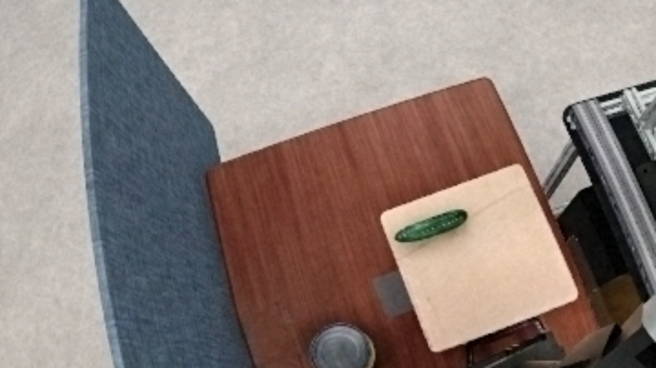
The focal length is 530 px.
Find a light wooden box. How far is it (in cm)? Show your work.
Location: (502, 265)
Edge pixels: (438, 191), (493, 333)
Span in the image = √((493 − 438)² + (333 − 191)²) = 152 px
Real span ≈ 15.1 cm
Depth = focal length × real span ÷ span in the image = 530 × 15.1 ÷ 152 = 52.7 cm
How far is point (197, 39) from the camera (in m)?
1.55
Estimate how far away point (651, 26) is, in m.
1.51
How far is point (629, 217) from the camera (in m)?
0.62
